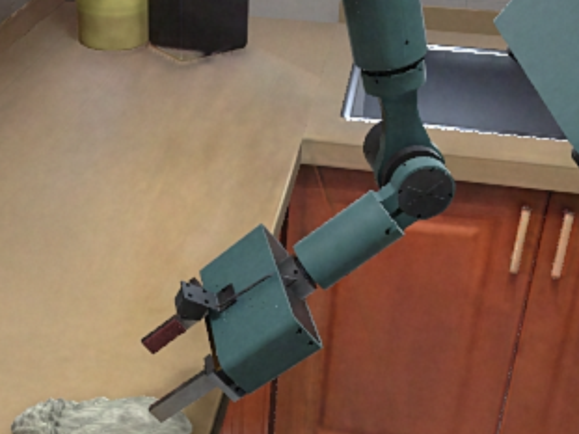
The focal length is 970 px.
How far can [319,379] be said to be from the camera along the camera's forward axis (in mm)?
1752

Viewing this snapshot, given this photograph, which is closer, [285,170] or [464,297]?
[285,170]

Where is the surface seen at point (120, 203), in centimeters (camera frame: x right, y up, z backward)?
(-22.7, 1.8, -128.2)

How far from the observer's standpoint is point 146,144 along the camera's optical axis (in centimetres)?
145.2

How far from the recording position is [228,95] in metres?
1.639

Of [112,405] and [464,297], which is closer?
[112,405]

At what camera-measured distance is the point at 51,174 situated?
1348 millimetres

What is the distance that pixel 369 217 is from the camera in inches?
31.39

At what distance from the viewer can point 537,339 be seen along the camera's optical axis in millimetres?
1642

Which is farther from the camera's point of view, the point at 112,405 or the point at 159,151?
the point at 159,151

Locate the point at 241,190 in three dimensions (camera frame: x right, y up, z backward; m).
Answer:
(-0.067, 0.036, -1.336)

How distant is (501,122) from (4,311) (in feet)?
3.942

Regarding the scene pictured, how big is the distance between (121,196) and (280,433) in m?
0.705

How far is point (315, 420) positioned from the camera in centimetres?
179.8

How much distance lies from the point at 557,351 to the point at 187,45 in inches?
32.73

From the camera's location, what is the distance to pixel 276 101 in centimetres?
162.8

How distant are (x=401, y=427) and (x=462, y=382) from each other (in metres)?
0.147

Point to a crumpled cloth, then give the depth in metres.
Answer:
[32, 429], 0.857 metres
